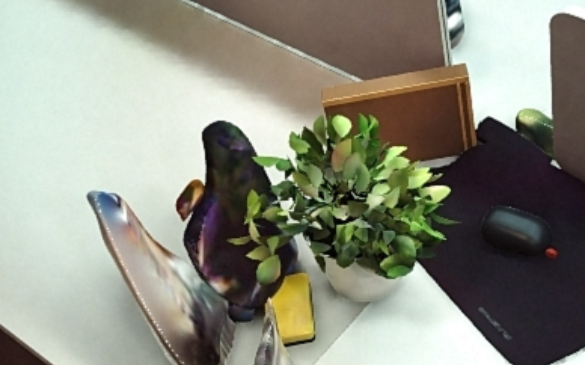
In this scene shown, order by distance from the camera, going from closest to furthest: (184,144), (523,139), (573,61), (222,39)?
(573,61)
(523,139)
(184,144)
(222,39)

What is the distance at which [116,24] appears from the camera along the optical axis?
2.235 metres

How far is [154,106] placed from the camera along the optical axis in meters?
2.058

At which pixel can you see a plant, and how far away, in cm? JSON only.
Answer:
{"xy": [350, 202], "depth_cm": 147.6}

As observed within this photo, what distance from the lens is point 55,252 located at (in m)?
1.870

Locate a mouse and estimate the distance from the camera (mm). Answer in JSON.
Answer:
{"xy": [522, 233], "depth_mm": 1655}

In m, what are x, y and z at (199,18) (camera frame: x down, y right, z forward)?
(-0.313, -0.177, 2.199)

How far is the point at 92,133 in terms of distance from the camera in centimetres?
204.2

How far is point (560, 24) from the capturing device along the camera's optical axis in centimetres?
153.4

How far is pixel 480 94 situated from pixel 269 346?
61.3cm

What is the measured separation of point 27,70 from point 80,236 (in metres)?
0.459

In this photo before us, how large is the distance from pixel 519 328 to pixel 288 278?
13.71 inches

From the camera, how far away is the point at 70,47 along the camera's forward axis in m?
2.215

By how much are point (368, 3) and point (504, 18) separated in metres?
0.353

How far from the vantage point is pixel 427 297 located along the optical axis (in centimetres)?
166.8

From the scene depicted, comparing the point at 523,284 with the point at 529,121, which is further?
the point at 529,121

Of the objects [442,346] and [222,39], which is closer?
[442,346]

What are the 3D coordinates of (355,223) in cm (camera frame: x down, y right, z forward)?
(5.3, 8.0, 146.7)

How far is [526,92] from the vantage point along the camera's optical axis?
1904mm

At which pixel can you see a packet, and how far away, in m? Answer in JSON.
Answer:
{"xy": [183, 317], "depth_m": 1.620}
